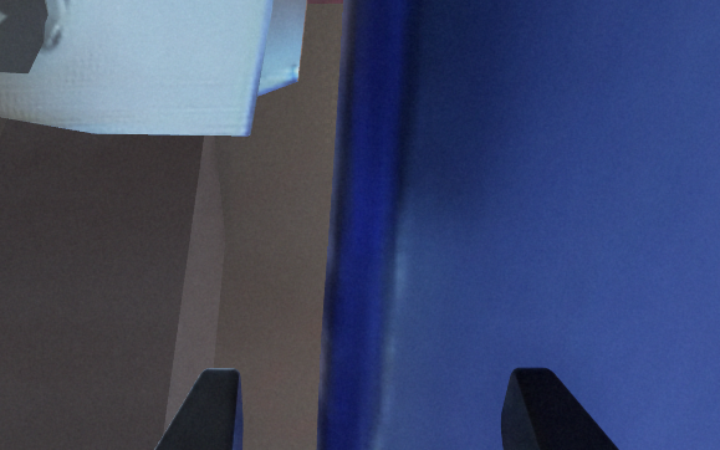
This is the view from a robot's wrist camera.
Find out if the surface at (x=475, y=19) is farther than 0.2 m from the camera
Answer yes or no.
No
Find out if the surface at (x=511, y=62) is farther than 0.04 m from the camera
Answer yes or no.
Yes
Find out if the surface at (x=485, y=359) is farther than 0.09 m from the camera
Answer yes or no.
Yes
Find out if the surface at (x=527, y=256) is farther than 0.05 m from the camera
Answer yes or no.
Yes
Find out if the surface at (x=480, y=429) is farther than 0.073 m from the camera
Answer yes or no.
Yes
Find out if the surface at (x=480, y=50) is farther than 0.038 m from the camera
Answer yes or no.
Yes
